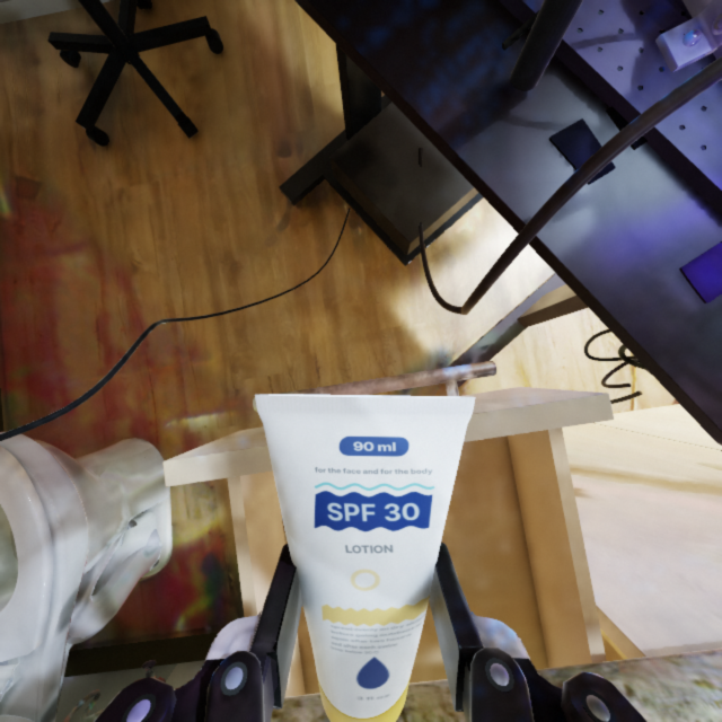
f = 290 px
<question>Is the toilet seat at (35, 564) more distant from the camera than 100 cm? (yes/no)</question>
<answer>no</answer>
<question>I'd like the distance from the camera to the spot at pixel (710, 285).</question>
<answer>26.1 cm or so.</answer>
<question>how far away is the spot at pixel (710, 285) from the white flat container at (364, 500)</question>
<answer>Just about 37.0 cm.</answer>
<question>What's the distance from my viewpoint to the spot at pixel (687, 153)?</question>
<answer>Depth: 25.8 cm.</answer>
<question>Does the white flat container at (364, 500) lie farther from the camera than the office chair at (114, 43)? (yes/no)</question>
<answer>no</answer>
<question>what is distance between the toilet seat at (35, 564) and the office chair at (114, 43)</question>
<answer>Around 147.1 cm.</answer>
<question>Which sits closer to the camera, the spot at pixel (147, 116) or the spot at pixel (450, 482), in this frame?</question>
<answer>The spot at pixel (450, 482) is closer to the camera.</answer>
<question>how far is the spot at pixel (125, 437) from the spot at pixel (205, 587) in real life</question>
<answer>About 57.0 cm, straight-line.</answer>
